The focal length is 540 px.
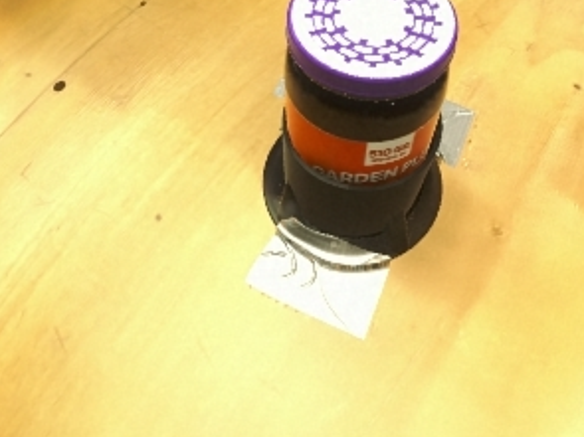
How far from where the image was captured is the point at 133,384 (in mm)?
274

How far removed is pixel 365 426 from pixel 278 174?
0.147 metres

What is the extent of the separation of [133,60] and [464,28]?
0.239m

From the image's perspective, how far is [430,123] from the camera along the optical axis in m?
0.217

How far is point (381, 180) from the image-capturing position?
24.2cm

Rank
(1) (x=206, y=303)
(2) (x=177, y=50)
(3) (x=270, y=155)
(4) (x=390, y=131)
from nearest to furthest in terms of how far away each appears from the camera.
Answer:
1. (4) (x=390, y=131)
2. (1) (x=206, y=303)
3. (3) (x=270, y=155)
4. (2) (x=177, y=50)

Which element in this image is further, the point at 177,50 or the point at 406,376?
the point at 177,50

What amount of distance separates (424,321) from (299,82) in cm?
14.9

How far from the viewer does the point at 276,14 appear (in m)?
0.371

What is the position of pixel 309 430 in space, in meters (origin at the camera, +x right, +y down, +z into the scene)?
(0.006, 0.108, 0.262)

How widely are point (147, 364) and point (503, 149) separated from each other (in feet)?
0.816

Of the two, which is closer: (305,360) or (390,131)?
(390,131)

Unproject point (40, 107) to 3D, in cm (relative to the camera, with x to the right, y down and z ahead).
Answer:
(-17.9, -7.4, 34.8)

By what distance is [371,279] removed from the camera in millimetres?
291

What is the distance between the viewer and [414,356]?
0.274m

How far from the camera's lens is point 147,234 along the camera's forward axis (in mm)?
308

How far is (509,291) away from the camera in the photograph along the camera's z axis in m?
0.284
